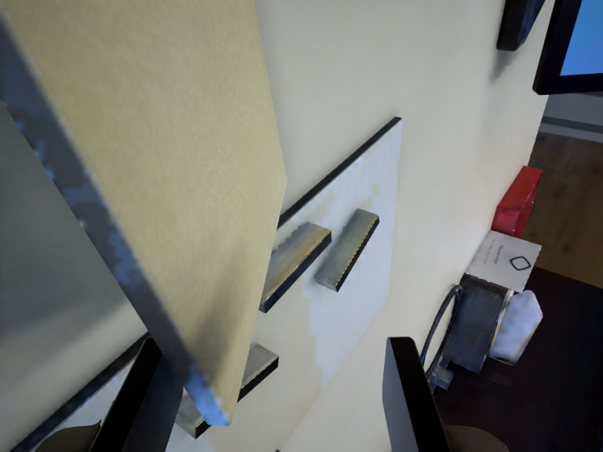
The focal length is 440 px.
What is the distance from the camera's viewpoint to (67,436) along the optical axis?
0.086 m

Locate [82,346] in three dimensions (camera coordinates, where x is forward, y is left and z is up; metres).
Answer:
(0.154, 0.077, -0.043)

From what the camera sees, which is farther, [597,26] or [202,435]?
[597,26]

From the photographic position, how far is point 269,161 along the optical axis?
0.177m

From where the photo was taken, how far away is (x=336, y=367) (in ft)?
1.218

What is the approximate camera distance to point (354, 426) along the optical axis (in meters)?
0.514

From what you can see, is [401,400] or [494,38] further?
[494,38]

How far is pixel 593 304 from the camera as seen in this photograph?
1.121m

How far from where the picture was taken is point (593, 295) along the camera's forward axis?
1.149 metres

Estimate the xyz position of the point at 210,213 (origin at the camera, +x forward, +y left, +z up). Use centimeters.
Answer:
(11.4, 2.4, 0.3)

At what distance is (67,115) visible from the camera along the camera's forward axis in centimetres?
6.2

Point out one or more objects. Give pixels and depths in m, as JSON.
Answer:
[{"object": "metal bar", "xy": [279, 264], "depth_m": 0.220}]

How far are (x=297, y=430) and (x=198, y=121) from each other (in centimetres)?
31.9

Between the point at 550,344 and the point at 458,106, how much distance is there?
816mm

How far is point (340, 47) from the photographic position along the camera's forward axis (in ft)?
0.752

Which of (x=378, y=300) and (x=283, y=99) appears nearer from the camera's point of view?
(x=283, y=99)

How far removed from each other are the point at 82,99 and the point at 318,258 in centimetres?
21.7

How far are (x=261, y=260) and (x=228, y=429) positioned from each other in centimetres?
13.6
